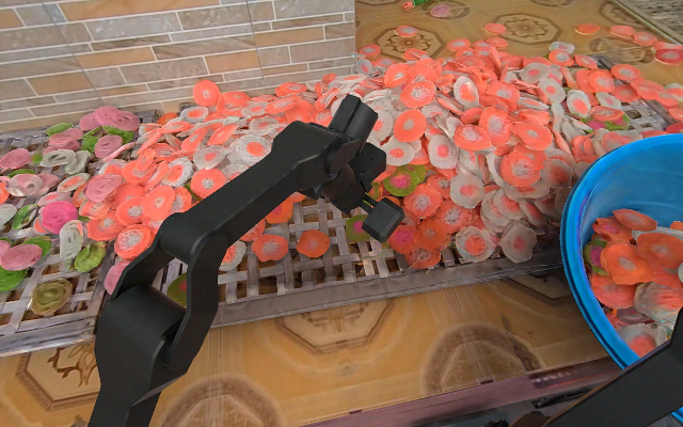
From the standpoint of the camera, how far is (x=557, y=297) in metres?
0.64

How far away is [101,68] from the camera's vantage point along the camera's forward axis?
0.87m

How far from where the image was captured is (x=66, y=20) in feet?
2.58

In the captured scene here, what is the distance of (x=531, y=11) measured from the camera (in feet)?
4.28

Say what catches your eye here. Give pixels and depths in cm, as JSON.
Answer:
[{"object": "pink disc", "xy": [32, 252], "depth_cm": 68.5}, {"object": "white cracker", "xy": [470, 98], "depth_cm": 77.6}, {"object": "lattice tray", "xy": [12, 339], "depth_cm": 59.5}, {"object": "coral cracker", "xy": [540, 140], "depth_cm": 69.2}]

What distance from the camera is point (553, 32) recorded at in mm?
1207

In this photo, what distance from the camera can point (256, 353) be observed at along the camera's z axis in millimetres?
590

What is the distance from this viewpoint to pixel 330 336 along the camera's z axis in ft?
1.98

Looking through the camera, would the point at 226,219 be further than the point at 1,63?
No

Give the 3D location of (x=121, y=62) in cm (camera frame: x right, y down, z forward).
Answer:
(-51.3, -35.1, 87.0)

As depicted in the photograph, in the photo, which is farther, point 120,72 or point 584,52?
point 584,52

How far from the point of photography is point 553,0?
1353mm

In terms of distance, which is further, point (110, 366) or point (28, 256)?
point (28, 256)

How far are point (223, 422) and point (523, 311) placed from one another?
0.50 metres

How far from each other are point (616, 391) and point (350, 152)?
1.162 ft

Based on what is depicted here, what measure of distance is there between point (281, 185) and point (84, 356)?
1.568 feet

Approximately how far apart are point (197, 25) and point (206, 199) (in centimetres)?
67.2

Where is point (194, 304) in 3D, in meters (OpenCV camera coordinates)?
(-0.120, 0.074, 0.305)
